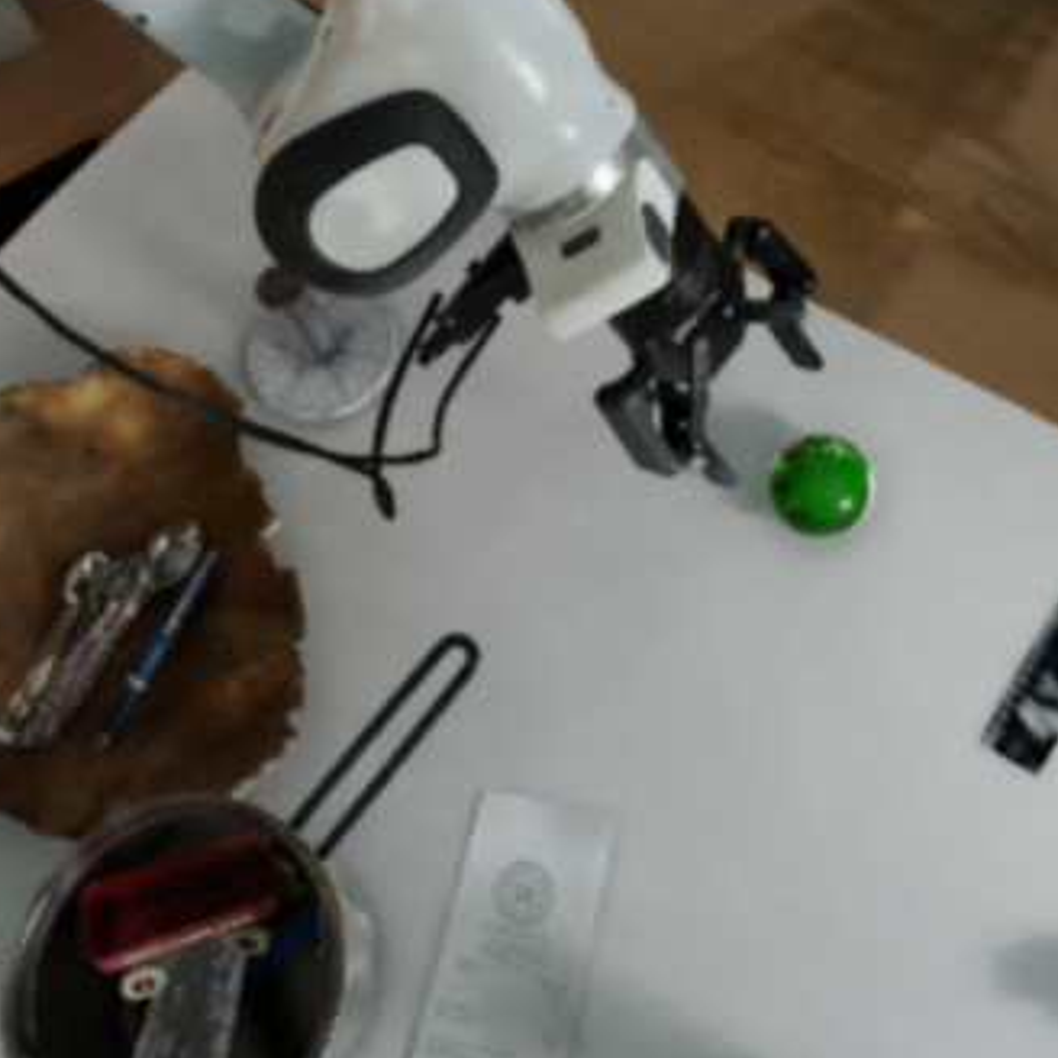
A gripper closing on the green ball @ (840,485) needs an opening of about 7 centimeters.
